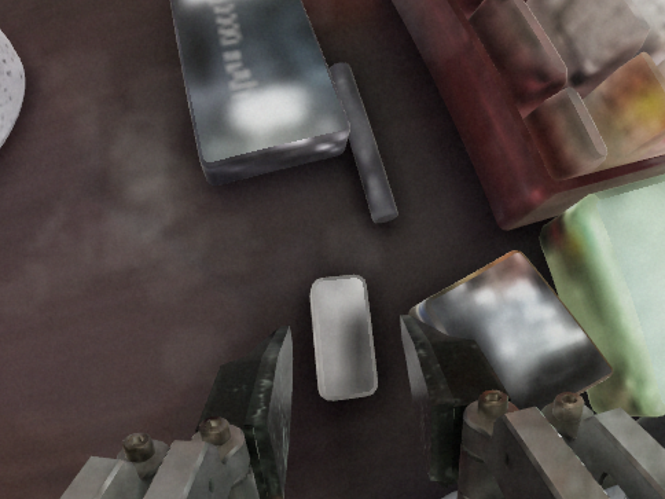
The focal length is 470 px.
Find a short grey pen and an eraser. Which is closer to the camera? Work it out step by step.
Short grey pen: at (368, 172), depth ~ 17.3 cm
Eraser: at (337, 345), depth ~ 15.1 cm
Comparison: 15.1 < 17.3
Closer: eraser
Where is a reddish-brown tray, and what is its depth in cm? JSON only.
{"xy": [466, 61], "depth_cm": 16.5}
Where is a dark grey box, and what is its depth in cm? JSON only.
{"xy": [285, 79], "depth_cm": 17.2}
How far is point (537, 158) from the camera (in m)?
0.143
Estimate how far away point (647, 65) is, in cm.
12.2
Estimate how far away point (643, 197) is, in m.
0.144
